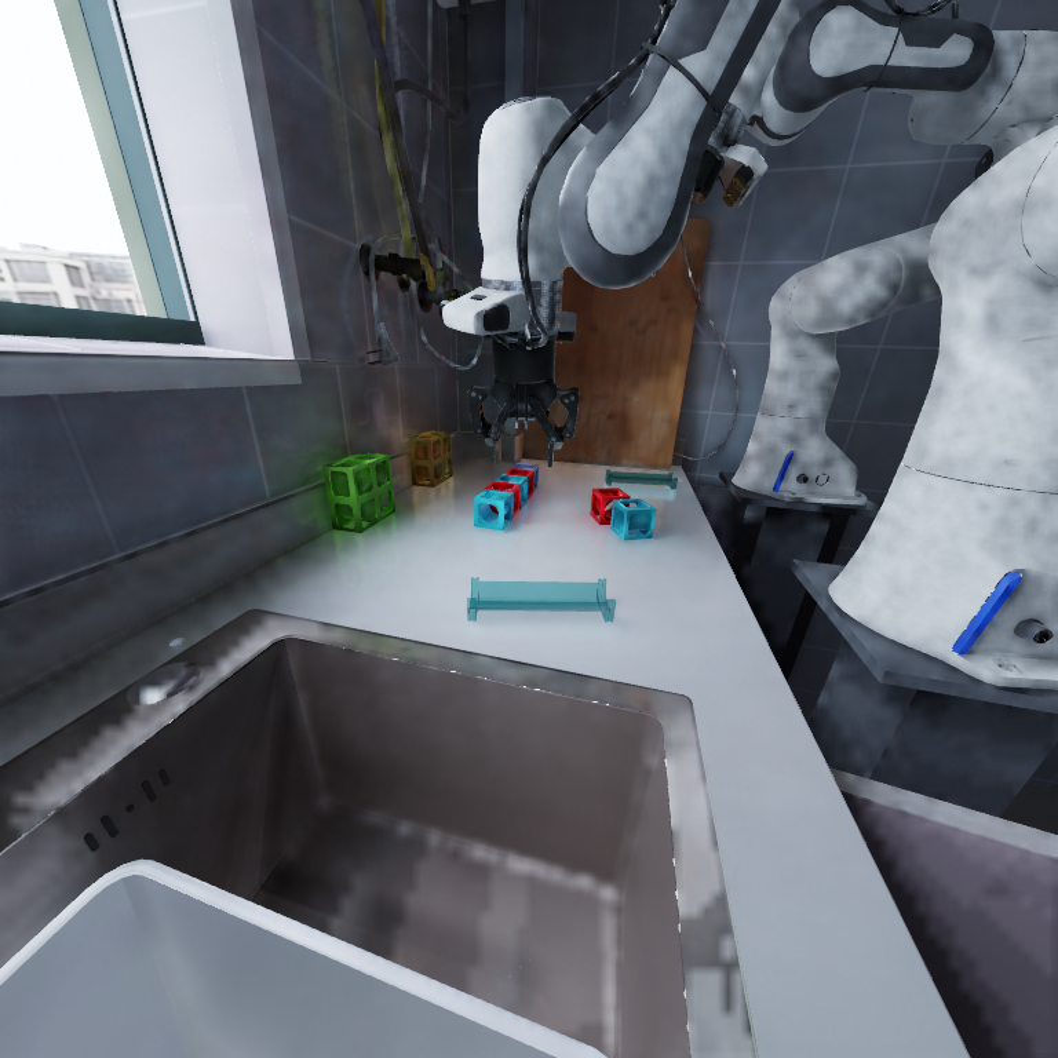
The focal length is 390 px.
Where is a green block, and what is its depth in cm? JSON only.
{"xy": [358, 485], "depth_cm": 52.8}
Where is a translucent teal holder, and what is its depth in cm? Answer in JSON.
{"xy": [506, 590], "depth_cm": 39.5}
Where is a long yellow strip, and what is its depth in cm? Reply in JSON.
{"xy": [382, 123], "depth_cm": 52.2}
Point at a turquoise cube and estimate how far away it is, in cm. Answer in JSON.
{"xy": [496, 496], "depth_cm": 58.5}
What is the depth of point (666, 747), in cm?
25.0
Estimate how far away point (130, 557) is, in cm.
32.9
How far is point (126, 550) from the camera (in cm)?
33.4
